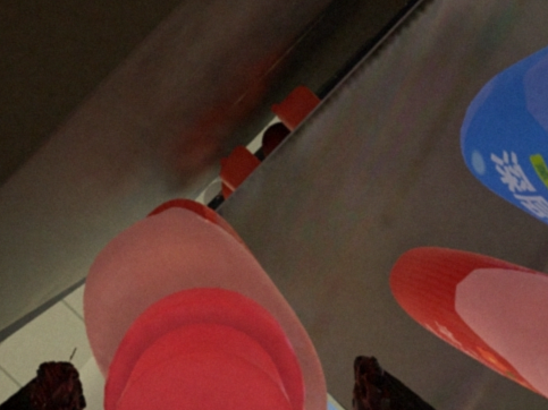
If I'm looking through this camera, how far away is the pink detergent bottle at <489, 309>? Give it in millimeters. -> roughly 193 mm
Distance of pixel <470, 295> from the lens? Give it in millimeters. -> roughly 204 mm
Between pixel <516, 355> and pixel <140, 300>, what's closest to the camera? -> pixel <140, 300>
is pixel <220, 362> nearer to camera compared to pixel <194, 255>
Reply YES or NO. -> YES
which one closer to camera, pixel <507, 268> or pixel <137, 346>? -> pixel <137, 346>
